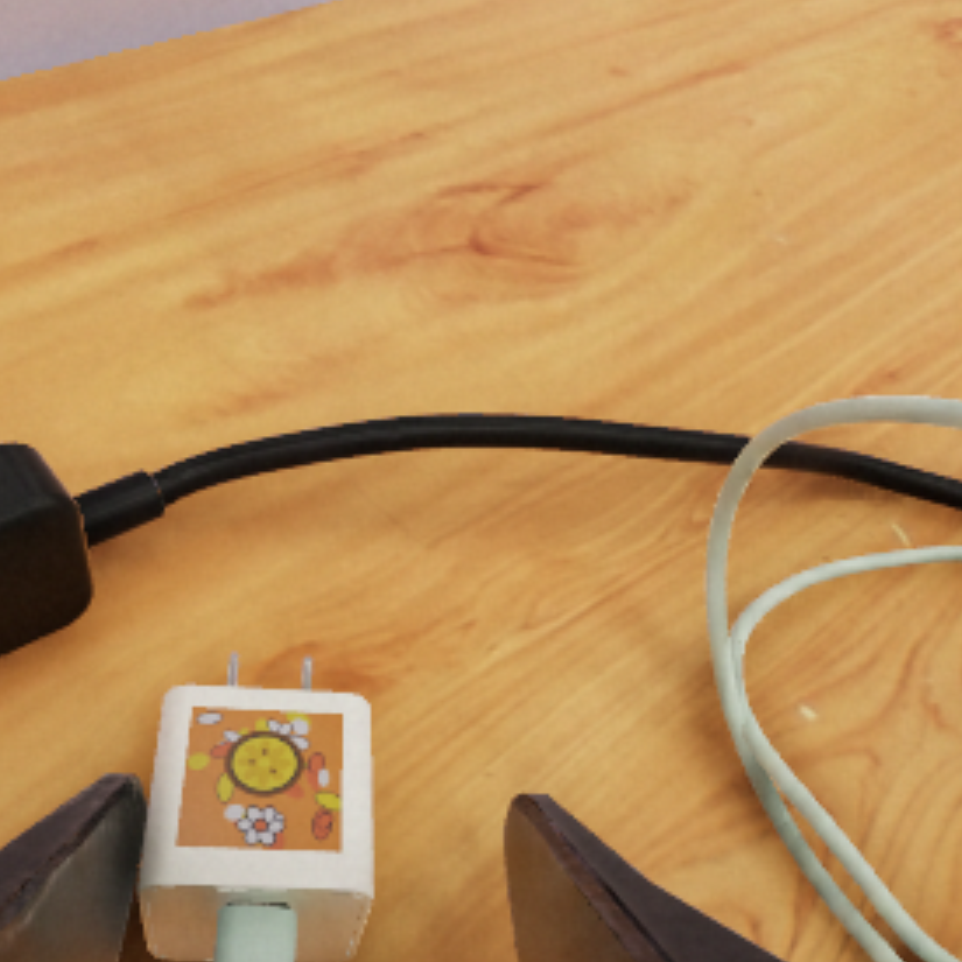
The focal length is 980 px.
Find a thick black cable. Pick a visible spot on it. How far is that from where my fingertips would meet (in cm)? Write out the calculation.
Where the fingertips would meet: pixel (332, 764), depth ≈ 14.3 cm
Thick black cable: pixel (271, 456), depth ≈ 19.1 cm
Ahead = object depth - fingertip depth = 19.1 - 14.3 = 4.8 cm
Right of the fingertips ≈ -1.4 cm
Down from the fingertips ≈ -5.1 cm
Total distance = √(ahead² + right² + down²) = √(4.8² + (-1.4)² + (-5.1)²) = 7.1 cm
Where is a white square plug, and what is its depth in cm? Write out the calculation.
Position in the image: (232, 750)
Edge pixels: (150, 806), (370, 812)
Apparent size = √((370 - 150)² + (812 - 806)²) = 220 px
Real size ≈ 3.1 cm
Distance = focal length × real size / apparent size = 980 × 3.1 / 220 = 13.8 cm
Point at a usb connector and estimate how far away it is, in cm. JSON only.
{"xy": [267, 949], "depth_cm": 13.0}
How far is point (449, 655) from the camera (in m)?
0.20
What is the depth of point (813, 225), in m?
0.32
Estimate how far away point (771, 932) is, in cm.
16.9
